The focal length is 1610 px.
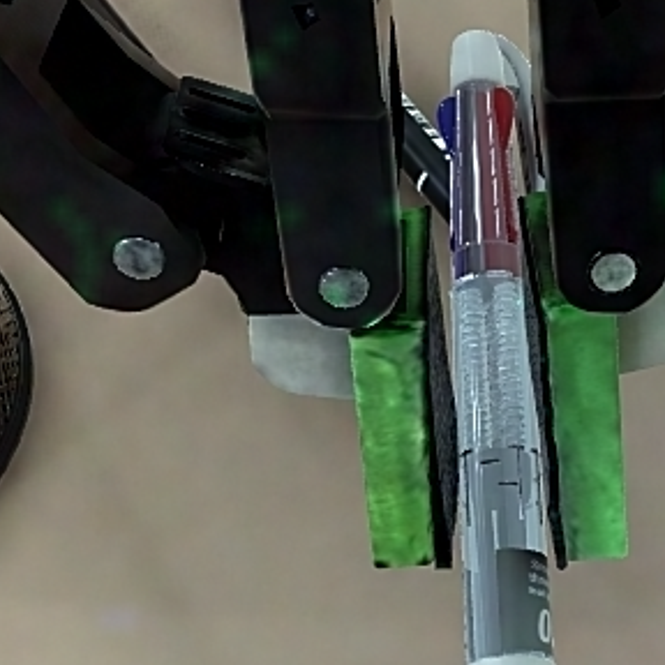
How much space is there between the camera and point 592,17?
142 millimetres

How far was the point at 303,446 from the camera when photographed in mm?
313

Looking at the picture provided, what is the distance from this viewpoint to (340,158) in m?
0.155

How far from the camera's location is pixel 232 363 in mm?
323

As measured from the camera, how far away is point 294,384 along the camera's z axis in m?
0.179

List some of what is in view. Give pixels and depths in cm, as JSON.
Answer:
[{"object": "pen", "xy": [469, 121], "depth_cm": 21.9}]

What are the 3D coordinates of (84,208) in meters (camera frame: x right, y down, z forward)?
(-0.024, -0.012, 0.159)

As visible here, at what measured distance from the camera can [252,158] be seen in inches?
6.55

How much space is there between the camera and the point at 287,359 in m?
0.177

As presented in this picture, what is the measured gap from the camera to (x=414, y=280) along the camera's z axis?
0.176 meters

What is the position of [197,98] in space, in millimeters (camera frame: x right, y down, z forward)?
(-14, -25, 172)
